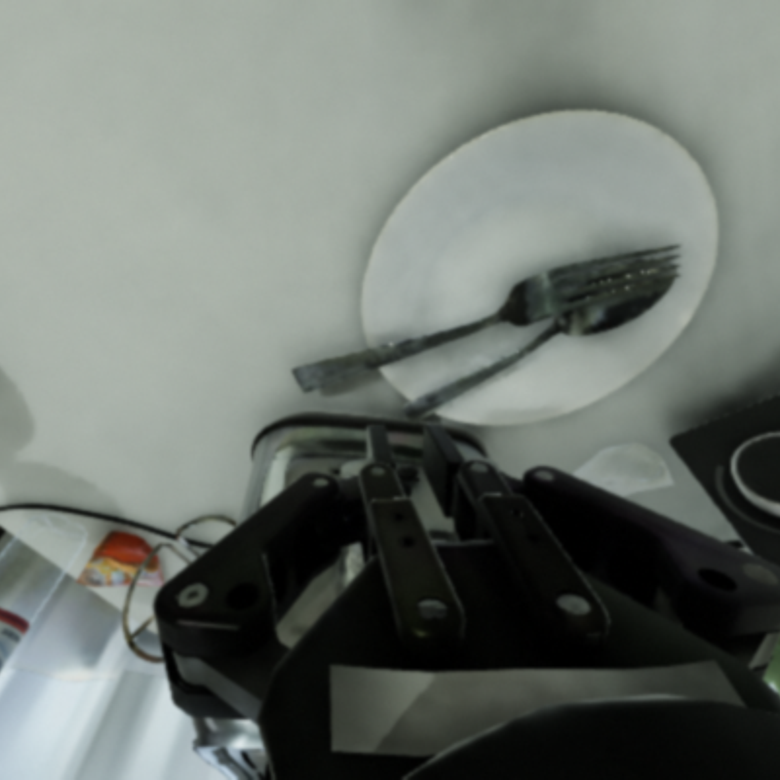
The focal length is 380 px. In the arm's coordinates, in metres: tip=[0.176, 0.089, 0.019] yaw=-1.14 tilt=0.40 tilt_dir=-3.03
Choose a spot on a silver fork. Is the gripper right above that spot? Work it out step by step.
Silver fork: pixel (525, 301)
Going straight down, the gripper lands at: (400, 356)
Gap right in the picture ≈ 0.065 m
Gap up in the picture ≈ 0.033 m
Picture right, in the arm's axes = (cos(yaw), sin(yaw)) = (cos(-1.14), sin(-1.14)) = (0.418, -0.909)
Picture up, in the arm's axes = (-sin(yaw), cos(yaw)) = (0.909, 0.418)
Move = gap right × picture right + gap up × picture up = 0.065 × (0.418, -0.909) + 0.033 × (0.909, 0.418) = (0.057, -0.045) m
Goal = tip + move = (0.176, 0.089) + (0.057, -0.045) = (0.233, 0.044) m
Length of the move = √(0.057² + (-0.045)²) = 0.073 m
Lined up (within 0.02 m)? 0.073 ≥ 0.02, so no
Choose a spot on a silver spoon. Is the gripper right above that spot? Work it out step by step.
Silver spoon: pixel (574, 318)
Going straight down, the gripper lands at: (400, 356)
Gap right in the picture ≈ 0.096 m
Gap up in the picture ≈ 0.022 m
Picture right, in the arm's axes = (cos(yaw), sin(yaw)) = (cos(-1.14), sin(-1.14)) = (0.418, -0.909)
Picture up, in the arm's axes = (-sin(yaw), cos(yaw)) = (0.909, 0.418)
Move = gap right × picture right + gap up × picture up = 0.096 × (0.418, -0.909) + 0.022 × (0.909, 0.418) = (0.060, -0.078) m
Goal = tip + move = (0.176, 0.089) + (0.060, -0.078) = (0.236, 0.011) m
Length of the move = √(0.060² + (-0.078)²) = 0.098 m
Lined up (within 0.02 m)? 0.098 ≥ 0.02, so no
